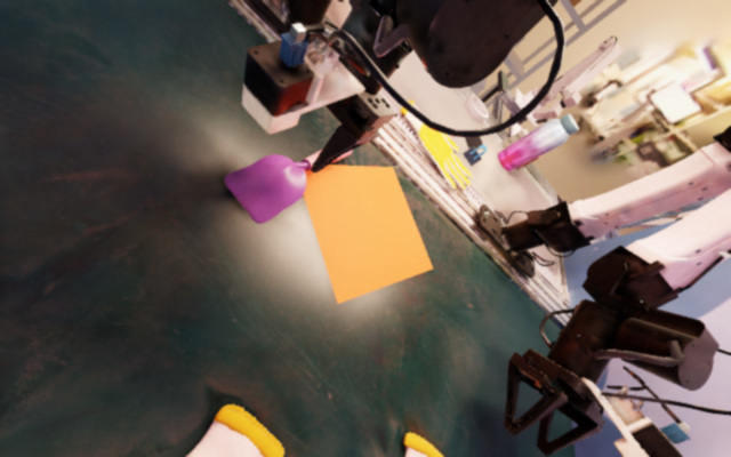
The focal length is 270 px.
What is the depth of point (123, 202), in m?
0.25
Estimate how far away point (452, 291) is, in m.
0.48
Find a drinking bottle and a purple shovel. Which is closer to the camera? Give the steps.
Drinking bottle: at (529, 146), depth ~ 77.4 cm
Purple shovel: at (256, 190), depth ~ 31.9 cm
Comparison: 31.9 < 77.4
Closer: purple shovel
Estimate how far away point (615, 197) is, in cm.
46.8
